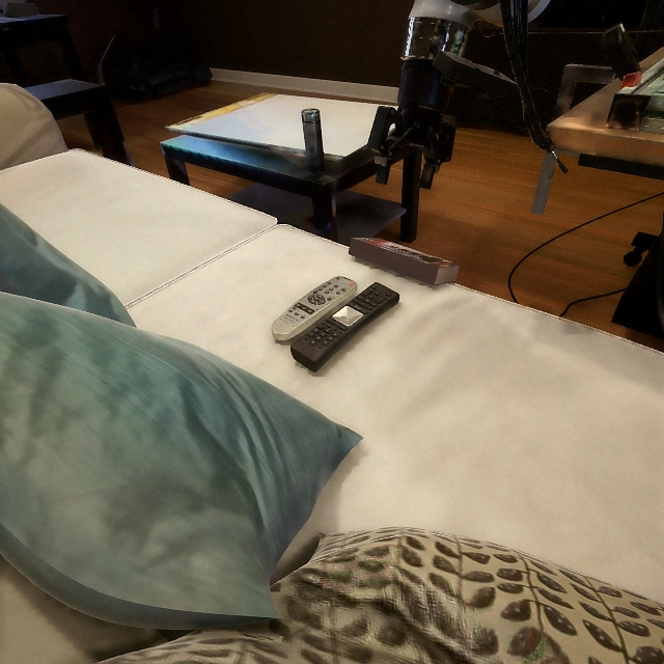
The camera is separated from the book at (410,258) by 74.4 centimeters.
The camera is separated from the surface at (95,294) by 61.3 centimeters.
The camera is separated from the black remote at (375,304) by 65.7 centimeters.
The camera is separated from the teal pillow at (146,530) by 24.0 centimeters.
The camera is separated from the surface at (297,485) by 36.8 centimeters.
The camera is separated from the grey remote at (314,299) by 68.5 centimeters.
